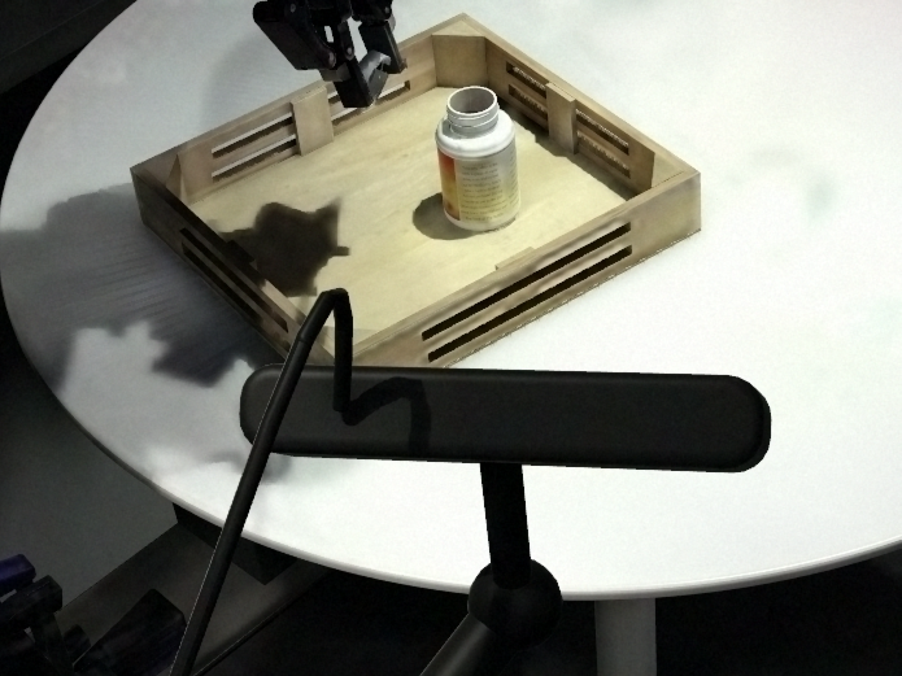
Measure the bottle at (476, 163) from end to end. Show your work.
Real span ≈ 10.2 cm
Edge pixels: (471, 87), (482, 230)
Span in pixels = √((482 - 471)² + (230 - 87)²) = 143 px
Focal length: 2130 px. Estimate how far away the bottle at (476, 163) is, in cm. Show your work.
Depth = focal length × real span / span in pixels = 2130 × 10.2 / 143 = 151.9 cm
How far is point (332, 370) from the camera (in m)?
0.707
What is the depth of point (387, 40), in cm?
140.6
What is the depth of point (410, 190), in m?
1.560
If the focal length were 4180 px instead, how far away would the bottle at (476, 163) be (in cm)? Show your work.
Depth = focal length × real span / span in pixels = 4180 × 10.2 / 143 = 298.2 cm
